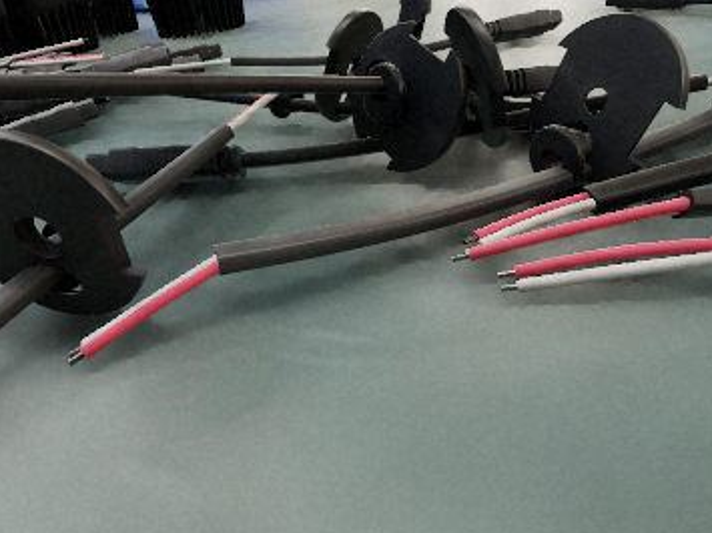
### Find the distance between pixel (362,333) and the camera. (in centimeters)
I'd say 5.9 cm.

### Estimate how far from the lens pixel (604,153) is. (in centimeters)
7.8 cm.

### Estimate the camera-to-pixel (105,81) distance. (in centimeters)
The camera is 6.6 cm from pixel (105,81).

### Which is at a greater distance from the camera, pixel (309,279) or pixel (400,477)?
Pixel (309,279), I'd say.

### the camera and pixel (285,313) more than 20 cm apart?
no

